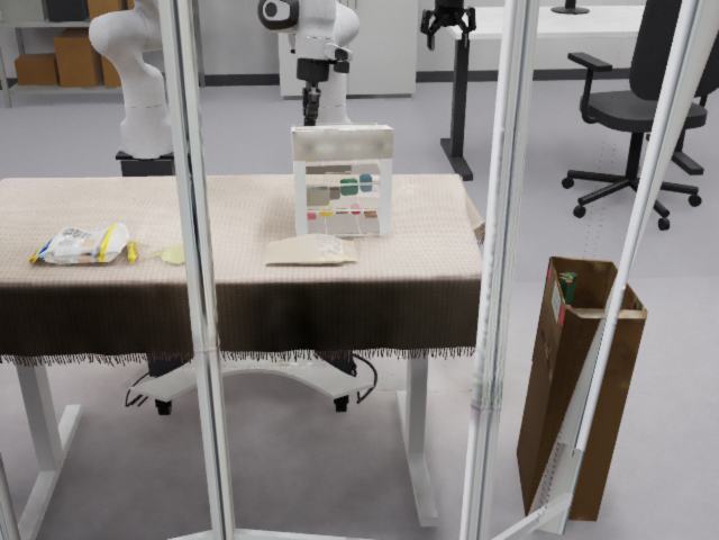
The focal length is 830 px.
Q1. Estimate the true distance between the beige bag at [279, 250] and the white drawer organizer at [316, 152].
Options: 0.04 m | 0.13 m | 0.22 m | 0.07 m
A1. 0.22 m

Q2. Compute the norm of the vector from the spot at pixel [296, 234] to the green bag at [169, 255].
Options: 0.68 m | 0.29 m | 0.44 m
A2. 0.29 m

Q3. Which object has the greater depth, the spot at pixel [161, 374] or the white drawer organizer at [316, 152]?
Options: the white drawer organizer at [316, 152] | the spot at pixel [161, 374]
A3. the spot at pixel [161, 374]

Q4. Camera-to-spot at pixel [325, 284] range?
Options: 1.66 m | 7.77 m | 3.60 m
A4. 1.66 m

